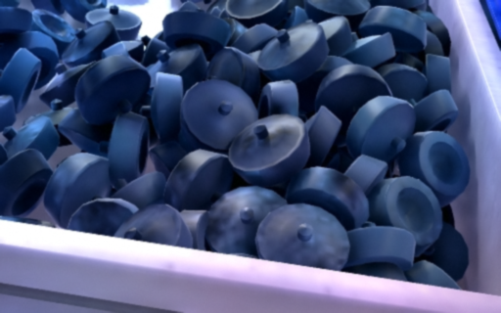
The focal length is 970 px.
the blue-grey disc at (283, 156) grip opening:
1.1 in
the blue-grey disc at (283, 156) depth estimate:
12.5 in
